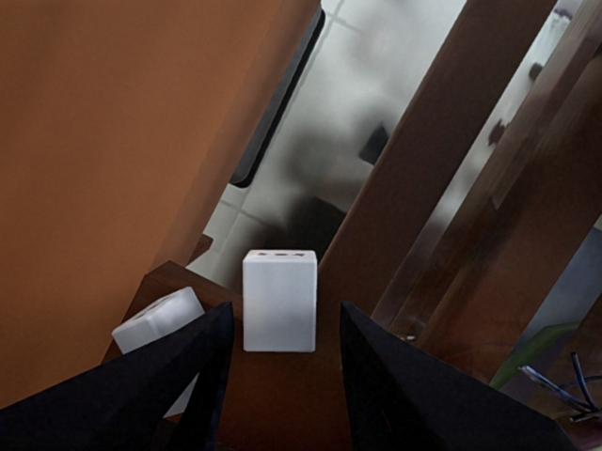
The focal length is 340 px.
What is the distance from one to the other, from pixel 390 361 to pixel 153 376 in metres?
0.044

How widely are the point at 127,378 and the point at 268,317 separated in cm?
5.9

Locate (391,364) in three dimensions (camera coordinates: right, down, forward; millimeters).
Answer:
(17, 27, 66)

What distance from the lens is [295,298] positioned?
11.5cm

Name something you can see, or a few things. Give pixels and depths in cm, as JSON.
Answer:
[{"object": "white block", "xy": [272, 296], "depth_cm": 11.5}]

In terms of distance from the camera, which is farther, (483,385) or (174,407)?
(174,407)

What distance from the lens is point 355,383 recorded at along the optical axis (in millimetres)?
101

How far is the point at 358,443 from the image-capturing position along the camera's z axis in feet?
0.296

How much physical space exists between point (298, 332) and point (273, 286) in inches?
0.72

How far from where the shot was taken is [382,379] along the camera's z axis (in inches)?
2.61

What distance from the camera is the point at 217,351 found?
0.108 metres

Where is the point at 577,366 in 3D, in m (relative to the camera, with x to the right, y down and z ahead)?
(0.091, 0.047, 0.113)

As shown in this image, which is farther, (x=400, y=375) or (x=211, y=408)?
(x=211, y=408)

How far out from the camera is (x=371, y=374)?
0.246 ft

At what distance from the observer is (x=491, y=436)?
0.144ft

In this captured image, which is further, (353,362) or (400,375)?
(353,362)

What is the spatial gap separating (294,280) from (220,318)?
0.027 meters

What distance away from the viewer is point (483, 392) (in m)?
0.055
